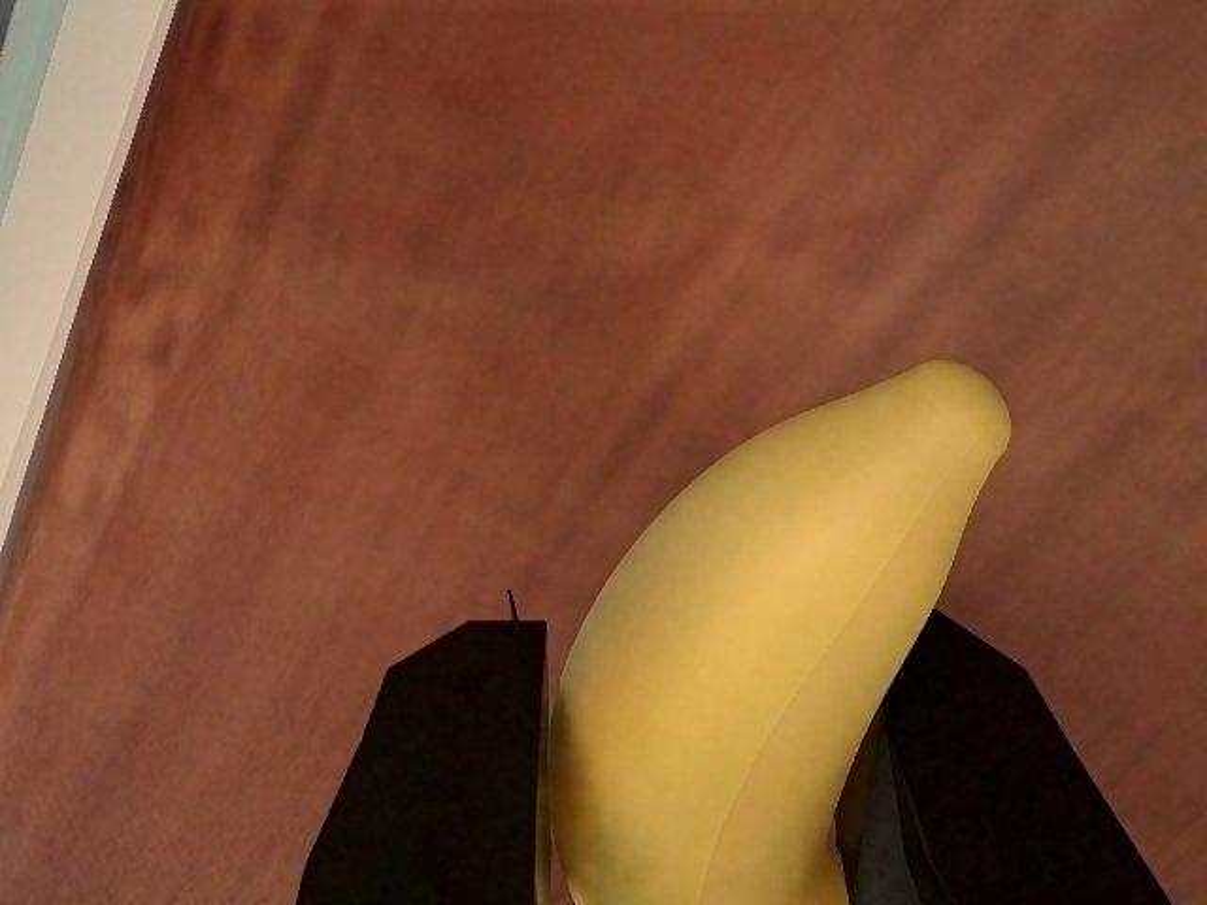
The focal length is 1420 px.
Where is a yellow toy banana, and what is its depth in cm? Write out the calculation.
Location: (772, 706)
Opposite edges: (609, 578), (893, 677)
Size in pixels = sqrt((893 - 609)^2 + (677 - 578)^2) = 301 px
Physical size ≈ 2.1 cm
Distance from the camera = focal length * physical size / size in pixels = 1420 * 2.1 / 301 = 9.9 cm
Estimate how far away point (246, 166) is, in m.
0.138
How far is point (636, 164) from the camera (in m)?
0.138
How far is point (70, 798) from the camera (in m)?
0.193
